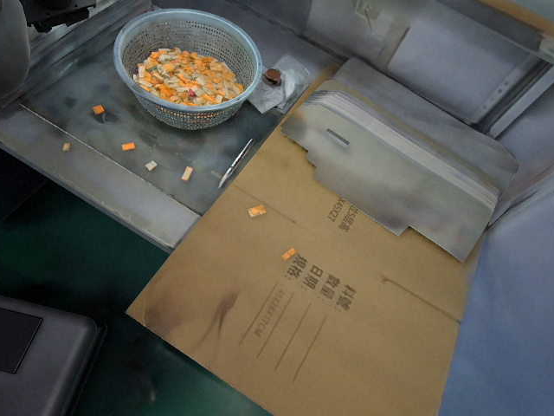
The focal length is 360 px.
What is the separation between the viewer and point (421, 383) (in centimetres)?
54.9

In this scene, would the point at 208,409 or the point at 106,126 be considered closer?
the point at 106,126

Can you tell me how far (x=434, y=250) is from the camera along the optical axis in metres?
0.668

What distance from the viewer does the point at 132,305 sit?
53.1cm

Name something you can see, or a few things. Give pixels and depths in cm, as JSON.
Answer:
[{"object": "brown cardboard sheet", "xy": [368, 282], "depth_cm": 61.2}, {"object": "light blue plastic colander", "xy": [219, 22], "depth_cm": 73.3}]

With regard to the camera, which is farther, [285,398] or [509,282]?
[509,282]

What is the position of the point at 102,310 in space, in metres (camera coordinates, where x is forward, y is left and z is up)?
(1.236, 0.601, -0.353)

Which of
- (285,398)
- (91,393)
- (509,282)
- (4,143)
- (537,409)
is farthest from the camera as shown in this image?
(91,393)

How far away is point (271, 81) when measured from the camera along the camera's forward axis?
784 mm

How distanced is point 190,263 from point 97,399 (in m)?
0.852

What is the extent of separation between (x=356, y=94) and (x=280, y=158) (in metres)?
0.241

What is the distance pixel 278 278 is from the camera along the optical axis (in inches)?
23.07

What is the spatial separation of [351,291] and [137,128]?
0.488m

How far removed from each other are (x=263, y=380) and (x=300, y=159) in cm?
39.6

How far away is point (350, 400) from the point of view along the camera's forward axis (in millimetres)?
520

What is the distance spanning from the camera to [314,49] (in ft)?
2.942

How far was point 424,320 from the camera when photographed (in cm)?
59.9

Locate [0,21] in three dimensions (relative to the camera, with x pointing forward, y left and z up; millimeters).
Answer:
(225, 175, 118)
